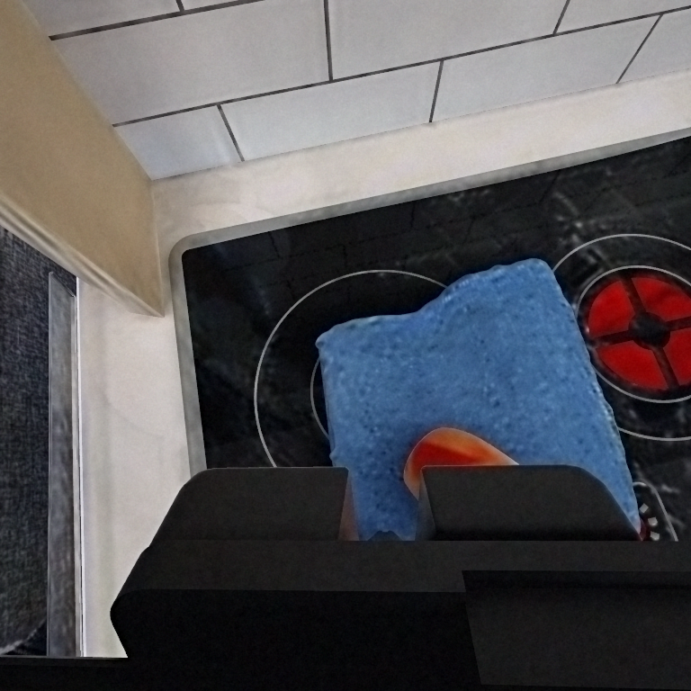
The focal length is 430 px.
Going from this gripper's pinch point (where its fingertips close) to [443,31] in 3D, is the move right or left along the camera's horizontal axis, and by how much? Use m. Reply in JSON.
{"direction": "right", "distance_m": 0.026}

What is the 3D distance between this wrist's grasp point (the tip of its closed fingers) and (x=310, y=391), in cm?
6.3

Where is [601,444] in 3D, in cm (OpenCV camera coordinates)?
(9.4, 3.6, 15.8)

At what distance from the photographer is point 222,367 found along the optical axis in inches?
7.22

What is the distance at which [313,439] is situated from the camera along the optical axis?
173 millimetres

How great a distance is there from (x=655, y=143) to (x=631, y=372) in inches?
4.59

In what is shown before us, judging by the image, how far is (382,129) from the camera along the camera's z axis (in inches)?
8.60

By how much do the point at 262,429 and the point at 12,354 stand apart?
286mm

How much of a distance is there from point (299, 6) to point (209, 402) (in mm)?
152

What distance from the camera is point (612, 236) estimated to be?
194 millimetres

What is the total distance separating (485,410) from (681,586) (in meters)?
0.130

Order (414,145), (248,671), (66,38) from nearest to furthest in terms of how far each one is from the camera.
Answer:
1. (248,671)
2. (66,38)
3. (414,145)

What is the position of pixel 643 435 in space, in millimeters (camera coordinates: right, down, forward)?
(116, 35, 168)

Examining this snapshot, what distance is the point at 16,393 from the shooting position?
13.31 inches

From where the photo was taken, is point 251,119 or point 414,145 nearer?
point 251,119

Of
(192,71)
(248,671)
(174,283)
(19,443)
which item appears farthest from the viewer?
(19,443)

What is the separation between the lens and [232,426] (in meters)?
0.176

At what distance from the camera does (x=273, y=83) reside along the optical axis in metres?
0.181

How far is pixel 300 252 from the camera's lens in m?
0.198

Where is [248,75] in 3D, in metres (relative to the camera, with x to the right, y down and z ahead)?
(-0.039, -0.110, 0.175)

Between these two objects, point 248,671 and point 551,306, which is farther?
point 551,306

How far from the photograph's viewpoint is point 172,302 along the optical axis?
0.195m

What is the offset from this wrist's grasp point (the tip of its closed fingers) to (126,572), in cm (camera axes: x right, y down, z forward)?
(-9.8, 1.8, 1.4)

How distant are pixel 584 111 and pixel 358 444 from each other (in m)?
0.203

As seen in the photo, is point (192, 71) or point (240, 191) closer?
point (192, 71)

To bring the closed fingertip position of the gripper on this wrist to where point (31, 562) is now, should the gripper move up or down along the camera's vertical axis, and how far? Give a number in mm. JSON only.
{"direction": "down", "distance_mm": 90}

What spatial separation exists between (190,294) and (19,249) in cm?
29.0
